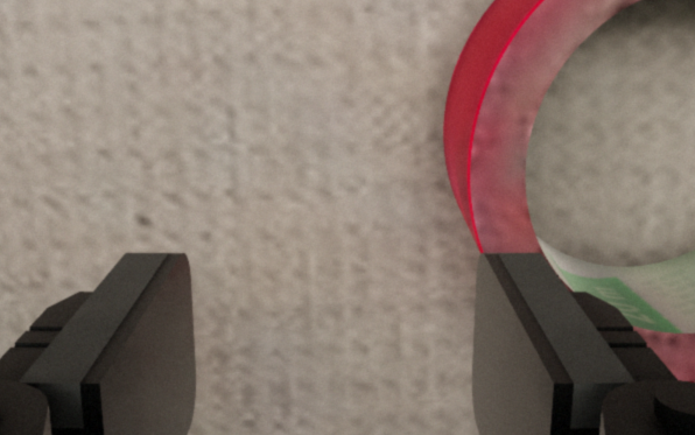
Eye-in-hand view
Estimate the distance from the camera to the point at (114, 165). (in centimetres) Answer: 22.9
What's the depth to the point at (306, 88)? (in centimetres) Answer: 22.4
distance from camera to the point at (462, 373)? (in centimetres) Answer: 24.6
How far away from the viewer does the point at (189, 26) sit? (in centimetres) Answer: 22.0
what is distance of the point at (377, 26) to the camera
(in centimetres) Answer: 22.0
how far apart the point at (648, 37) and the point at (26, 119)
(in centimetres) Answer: 15.9
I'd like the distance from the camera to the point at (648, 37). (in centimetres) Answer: 22.1
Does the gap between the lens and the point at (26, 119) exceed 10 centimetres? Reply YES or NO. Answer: YES.
